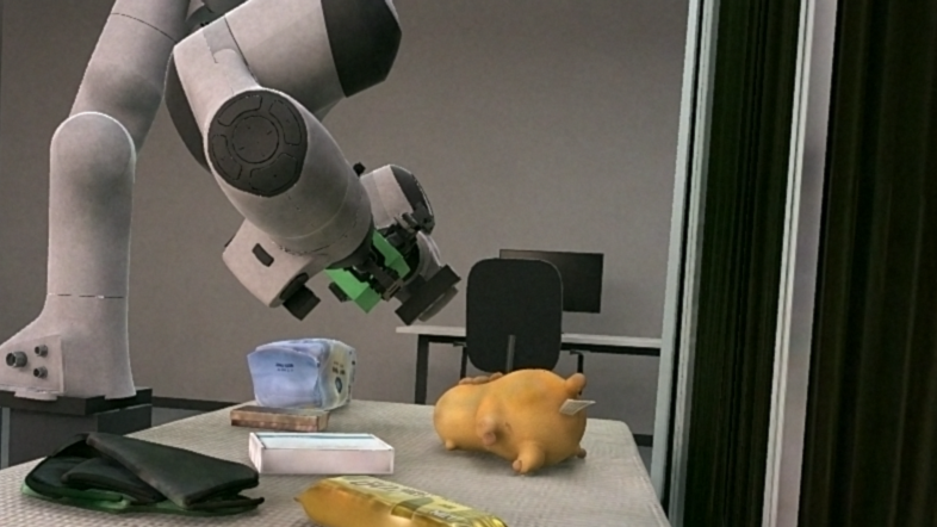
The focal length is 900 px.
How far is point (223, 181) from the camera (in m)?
0.611
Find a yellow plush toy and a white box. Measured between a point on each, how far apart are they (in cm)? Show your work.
Yellow plush toy: pixel (532, 400), depth ~ 94.3 cm
White box: pixel (320, 459), depth ~ 87.5 cm
Offset in the image plane ~ 22.4 cm
Depth offset = 94.3 - 87.5 = 6.8 cm
Distance = sqrt(offset in the image plane**2 + depth offset**2) = sqrt(22.4**2 + 6.8**2) = 23.4 cm
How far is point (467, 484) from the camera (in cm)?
86.4
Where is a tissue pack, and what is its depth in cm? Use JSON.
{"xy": [324, 378], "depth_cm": 131.6}
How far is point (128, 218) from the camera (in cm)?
126.2
